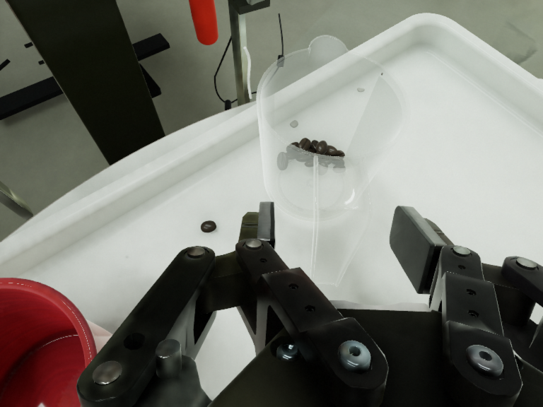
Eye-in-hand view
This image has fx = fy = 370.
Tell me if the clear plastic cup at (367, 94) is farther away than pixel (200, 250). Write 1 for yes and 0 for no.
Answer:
1
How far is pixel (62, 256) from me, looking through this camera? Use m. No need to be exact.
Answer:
0.24 m or so.
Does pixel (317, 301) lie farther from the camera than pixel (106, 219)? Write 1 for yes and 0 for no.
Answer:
0
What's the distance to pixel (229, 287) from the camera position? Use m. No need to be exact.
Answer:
Estimated at 0.12 m.
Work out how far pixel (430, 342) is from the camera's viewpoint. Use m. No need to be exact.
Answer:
It's roughly 0.09 m from the lens.
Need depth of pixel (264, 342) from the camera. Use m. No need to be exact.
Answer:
I'd estimate 0.10 m.
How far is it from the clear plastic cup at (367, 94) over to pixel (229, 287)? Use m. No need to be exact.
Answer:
Estimated: 0.16 m.
